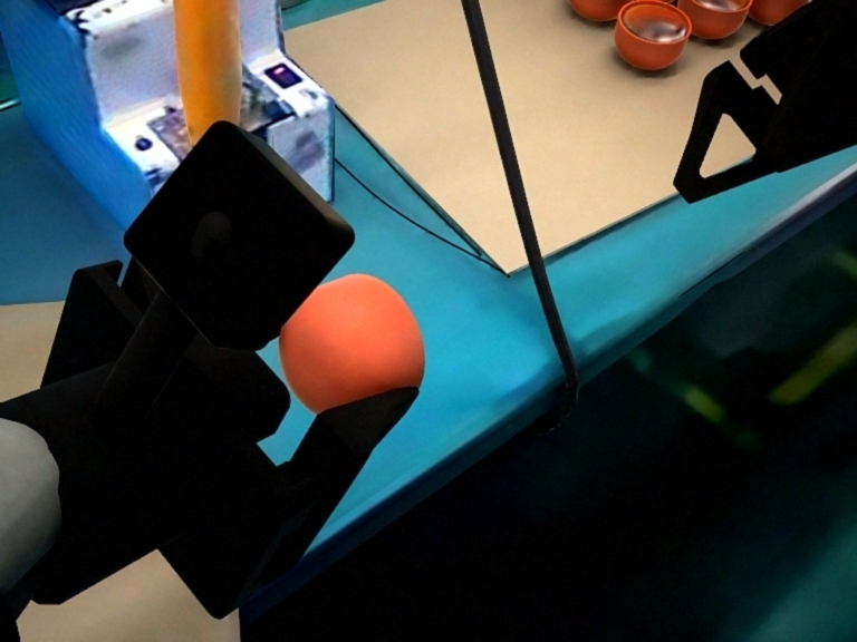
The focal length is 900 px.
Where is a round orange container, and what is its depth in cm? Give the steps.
Position in the image: (638, 23)
Opposite edges: (616, 26), (686, 43)
Apparent size = √((686 − 616)² + (43 − 26)²) = 72 px
Actual size ≈ 5.4 cm
Depth = focal length × actual size / apparent size = 900 × 5.4 / 72 = 67.5 cm
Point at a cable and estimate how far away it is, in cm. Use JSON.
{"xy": [482, 36], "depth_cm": 37.8}
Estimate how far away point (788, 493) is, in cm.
135.1
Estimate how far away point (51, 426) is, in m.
0.234
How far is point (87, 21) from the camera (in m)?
0.454
